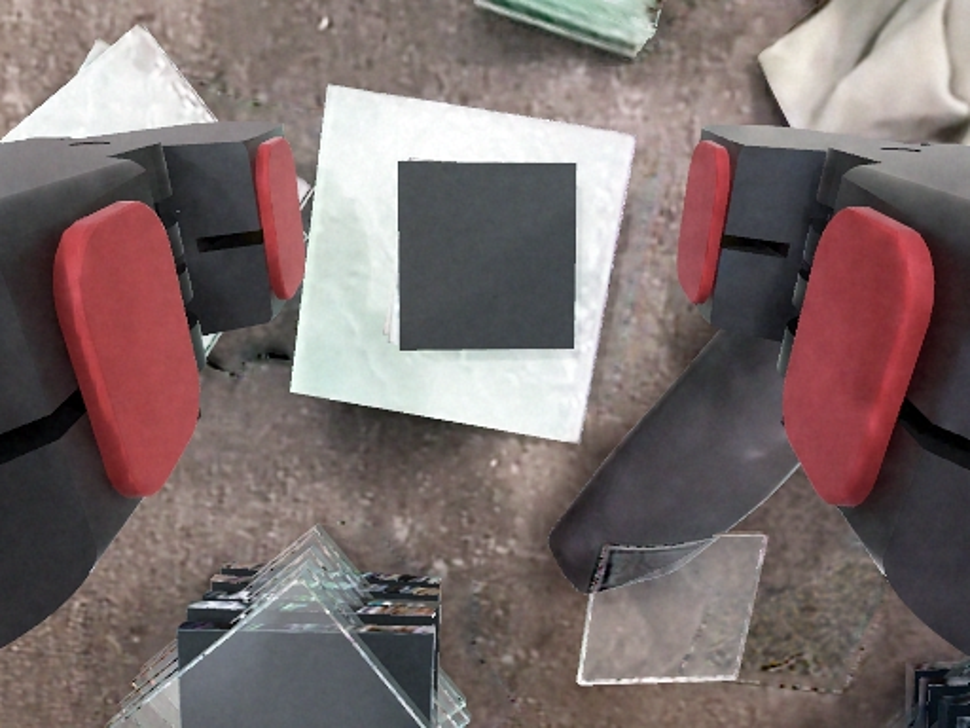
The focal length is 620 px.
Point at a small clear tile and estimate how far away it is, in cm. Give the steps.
Position in the image: (624, 637)
Endpoints: (587, 607), (753, 607)
Apparent size = 753 - 587 = 166 px
Physical size ~ 6.5 cm
Distance from the camera = focal length * physical size / apparent size = 620 * 6.5 / 166 = 24.3 cm
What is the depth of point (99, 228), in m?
0.067
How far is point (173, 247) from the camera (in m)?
0.108
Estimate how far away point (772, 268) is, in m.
0.125
